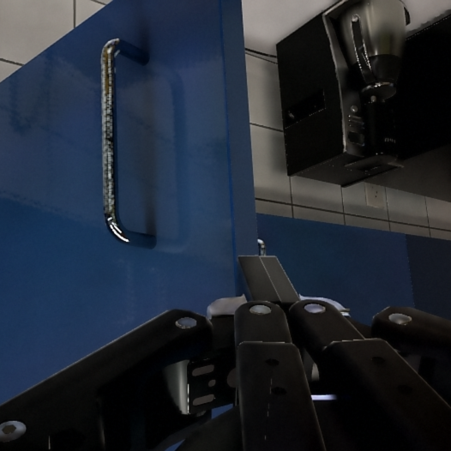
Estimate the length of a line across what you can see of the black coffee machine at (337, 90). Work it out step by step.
Physical span ≈ 43.4 cm
Edge pixels: (330, 6), (347, 186)
Span in the image = √((347 - 330)² + (186 - 6)²) = 181 px
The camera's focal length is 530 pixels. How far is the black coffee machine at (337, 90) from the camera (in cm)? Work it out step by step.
Distance from the camera = focal length · physical span / span in the image = 530 · 43.4 / 181 = 127.1 cm
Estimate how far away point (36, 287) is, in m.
0.34
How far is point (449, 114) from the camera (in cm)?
121.8
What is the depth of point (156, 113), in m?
0.28
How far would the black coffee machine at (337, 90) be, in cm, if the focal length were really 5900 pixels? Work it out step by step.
Distance from the camera = focal length · physical span / span in the image = 5900 · 43.4 / 181 = 1414.7 cm
